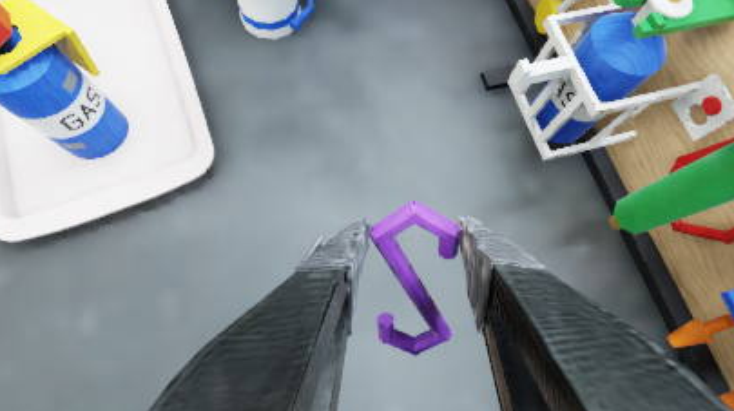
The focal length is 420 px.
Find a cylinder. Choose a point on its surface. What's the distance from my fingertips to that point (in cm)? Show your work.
Where the fingertips would meet: at (413, 222), depth ≈ 12.2 cm
Cylinder: at (91, 125), depth ≈ 27.4 cm
Forward = object depth − fingertip depth = 27.4 − 12.2 = 15.2 cm
Right of the fingertips ≈ -20.1 cm
Down from the fingertips ≈ -3.9 cm
Straight-line distance = √(forward² + right² + down²) = √(15.2² + (-20.1)² + (-3.9)²) = 25.5 cm
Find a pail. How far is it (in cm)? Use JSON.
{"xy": [280, 17], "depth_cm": 34.5}
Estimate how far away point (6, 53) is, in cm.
21.6
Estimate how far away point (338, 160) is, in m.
0.323
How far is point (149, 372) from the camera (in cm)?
25.7
